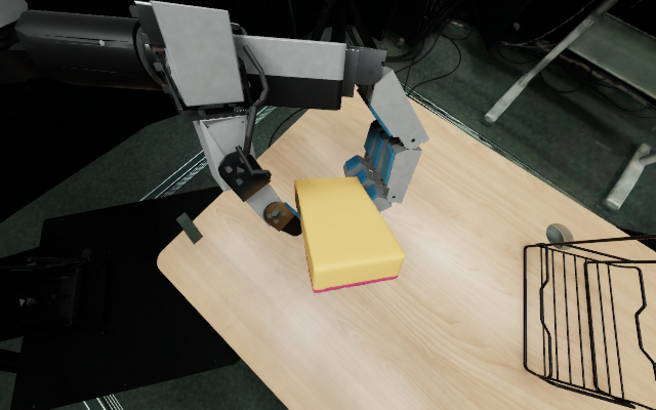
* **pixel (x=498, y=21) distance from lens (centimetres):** 125.2
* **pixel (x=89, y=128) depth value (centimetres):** 99.9
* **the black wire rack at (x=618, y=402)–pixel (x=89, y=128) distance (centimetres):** 184.0
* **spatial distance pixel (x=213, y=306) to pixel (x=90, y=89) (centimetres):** 125.9
